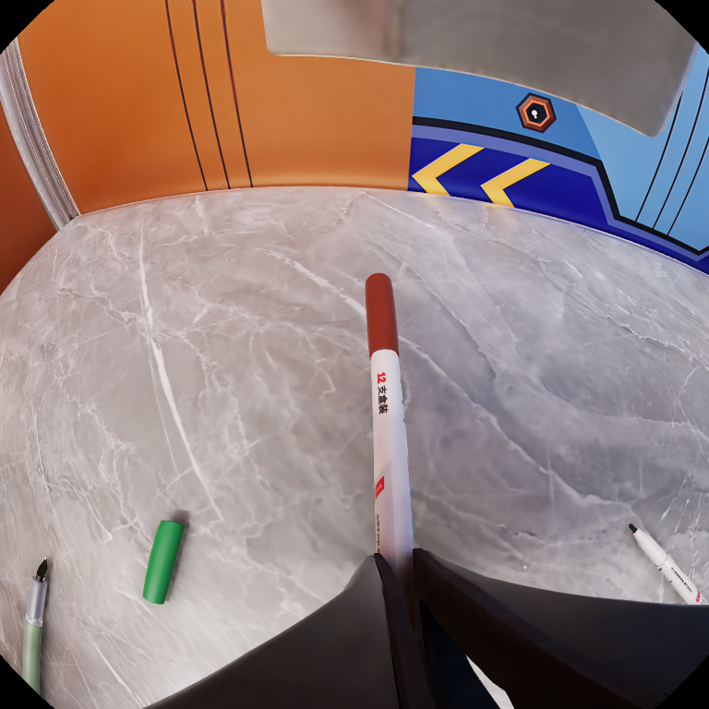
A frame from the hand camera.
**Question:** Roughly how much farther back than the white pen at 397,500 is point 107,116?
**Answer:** The depth of point 107,116 exceeds that of the white pen at 397,500 by 19.3 centimeters.

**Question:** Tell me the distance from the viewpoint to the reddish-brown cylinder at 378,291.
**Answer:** The camera depth at the reddish-brown cylinder at 378,291 is 12.7 centimeters.

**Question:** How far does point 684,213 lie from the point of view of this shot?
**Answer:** The estimated depth of point 684,213 from the camera is 24.5 centimeters.

